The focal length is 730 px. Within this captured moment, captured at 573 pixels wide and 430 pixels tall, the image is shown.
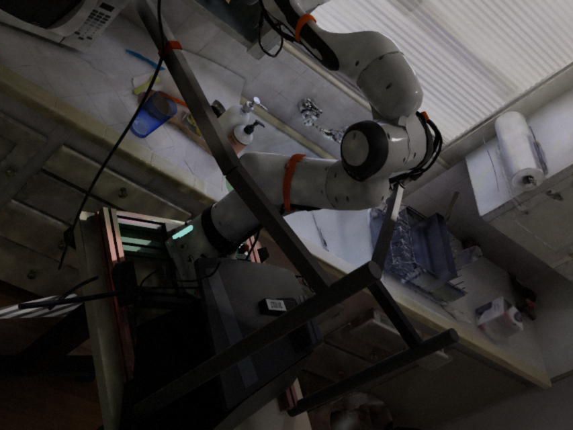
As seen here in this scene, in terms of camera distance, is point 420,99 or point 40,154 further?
point 40,154

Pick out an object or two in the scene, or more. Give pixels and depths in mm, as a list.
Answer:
- dish rack [429, 265]: 2806 mm
- drinking glass [158, 102]: 2127 mm

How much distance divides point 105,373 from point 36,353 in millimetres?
821

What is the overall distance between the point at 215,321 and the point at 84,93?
34.13 inches

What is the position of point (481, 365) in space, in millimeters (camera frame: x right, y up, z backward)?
(824, -633, -3090)

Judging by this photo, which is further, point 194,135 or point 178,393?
point 194,135

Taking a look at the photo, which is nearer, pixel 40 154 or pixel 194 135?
pixel 40 154

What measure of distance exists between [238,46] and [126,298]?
115.5 centimetres

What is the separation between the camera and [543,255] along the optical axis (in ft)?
9.54

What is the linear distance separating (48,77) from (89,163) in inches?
10.39

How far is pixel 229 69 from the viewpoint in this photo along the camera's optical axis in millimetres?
2555

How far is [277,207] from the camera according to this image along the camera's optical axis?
5.659 feet

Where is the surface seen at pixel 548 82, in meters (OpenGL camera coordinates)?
(0.944, 0.478, -2.641)

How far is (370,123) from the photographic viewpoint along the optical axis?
1403mm

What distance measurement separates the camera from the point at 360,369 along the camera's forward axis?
3057 mm

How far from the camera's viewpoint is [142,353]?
1606mm

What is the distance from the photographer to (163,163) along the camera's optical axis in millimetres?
2150

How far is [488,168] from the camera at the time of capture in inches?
110.06
